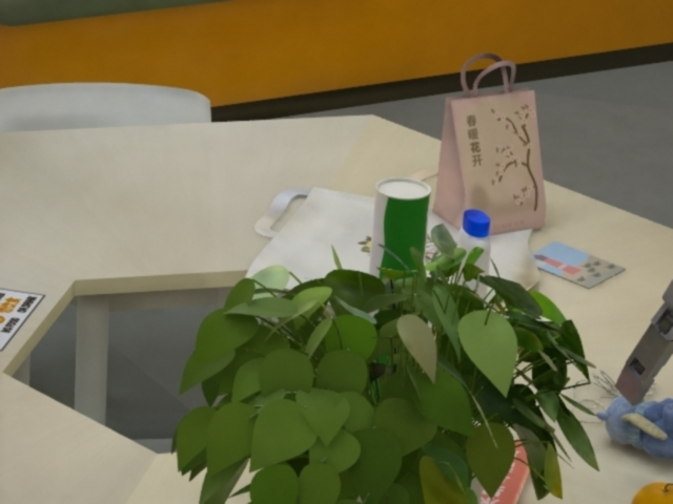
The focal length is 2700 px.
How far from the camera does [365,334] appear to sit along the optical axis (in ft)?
9.848

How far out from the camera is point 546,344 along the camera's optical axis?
125.93 inches

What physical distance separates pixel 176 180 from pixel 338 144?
0.327 metres

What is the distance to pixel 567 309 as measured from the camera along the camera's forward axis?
3.933m

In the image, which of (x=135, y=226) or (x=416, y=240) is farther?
(x=135, y=226)

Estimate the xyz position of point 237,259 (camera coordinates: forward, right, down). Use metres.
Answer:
(4.021, -0.148, 0.012)

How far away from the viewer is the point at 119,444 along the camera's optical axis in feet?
11.344

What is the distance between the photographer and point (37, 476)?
336.7 cm

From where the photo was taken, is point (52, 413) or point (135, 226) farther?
point (135, 226)

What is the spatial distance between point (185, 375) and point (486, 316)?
344 mm

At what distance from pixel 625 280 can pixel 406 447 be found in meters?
1.180

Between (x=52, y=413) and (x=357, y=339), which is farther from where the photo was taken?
(x=52, y=413)

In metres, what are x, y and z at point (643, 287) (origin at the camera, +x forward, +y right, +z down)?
(4.024, 0.457, 0.052)

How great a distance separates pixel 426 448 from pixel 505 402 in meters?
0.117

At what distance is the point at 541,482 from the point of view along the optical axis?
314.4 centimetres

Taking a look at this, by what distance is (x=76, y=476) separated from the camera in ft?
11.067

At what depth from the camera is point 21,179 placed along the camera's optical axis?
4258 millimetres
